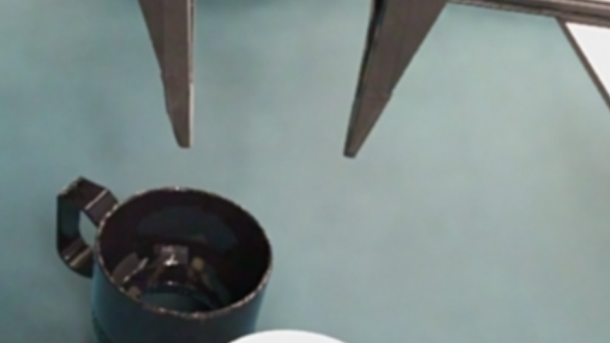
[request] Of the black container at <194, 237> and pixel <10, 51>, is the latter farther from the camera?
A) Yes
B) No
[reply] A) Yes
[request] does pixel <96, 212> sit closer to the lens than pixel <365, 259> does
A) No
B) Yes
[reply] B) Yes
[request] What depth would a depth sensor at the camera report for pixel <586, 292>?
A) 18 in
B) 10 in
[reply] A) 18 in
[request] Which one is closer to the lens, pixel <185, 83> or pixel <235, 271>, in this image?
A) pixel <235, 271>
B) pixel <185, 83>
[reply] B) pixel <185, 83>
